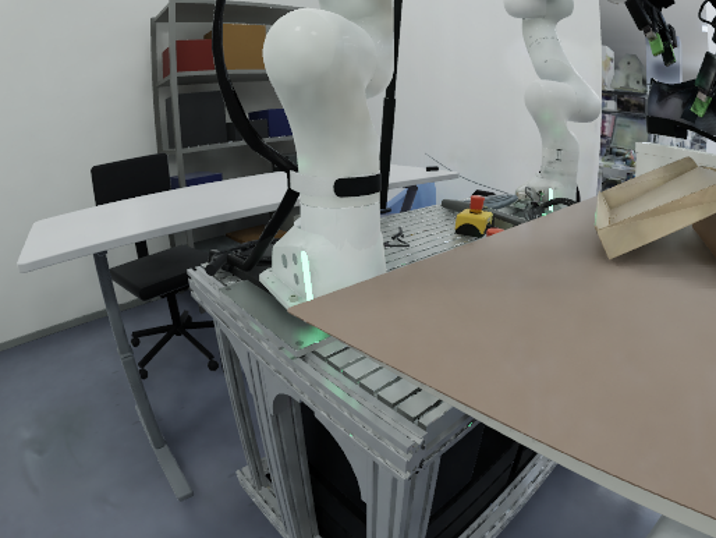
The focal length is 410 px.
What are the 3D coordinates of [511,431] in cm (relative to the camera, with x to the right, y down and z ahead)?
(9.0, 9.5, 21.7)

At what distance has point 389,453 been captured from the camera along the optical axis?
1.282 ft

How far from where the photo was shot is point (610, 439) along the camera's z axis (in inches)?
7.18

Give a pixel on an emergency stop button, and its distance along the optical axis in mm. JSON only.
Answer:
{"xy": [471, 226], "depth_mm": 940}

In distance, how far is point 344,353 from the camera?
1.675 feet

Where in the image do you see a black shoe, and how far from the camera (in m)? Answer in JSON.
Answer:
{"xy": [662, 96], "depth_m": 0.513}

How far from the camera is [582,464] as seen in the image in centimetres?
18.1

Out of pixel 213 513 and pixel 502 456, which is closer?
pixel 502 456

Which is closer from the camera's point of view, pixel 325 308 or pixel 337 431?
pixel 325 308

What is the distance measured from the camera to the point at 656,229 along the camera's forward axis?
38.9cm

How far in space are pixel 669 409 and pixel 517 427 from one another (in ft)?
0.348

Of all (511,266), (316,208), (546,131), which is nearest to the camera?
(511,266)

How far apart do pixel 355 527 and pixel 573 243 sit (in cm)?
65.5

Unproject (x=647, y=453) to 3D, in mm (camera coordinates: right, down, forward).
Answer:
(154, 98, 167)

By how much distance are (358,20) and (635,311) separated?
1.560ft

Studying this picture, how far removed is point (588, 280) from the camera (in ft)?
1.273

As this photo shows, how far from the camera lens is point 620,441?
180 mm

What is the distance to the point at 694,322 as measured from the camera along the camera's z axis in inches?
11.25

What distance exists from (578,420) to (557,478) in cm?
117.1
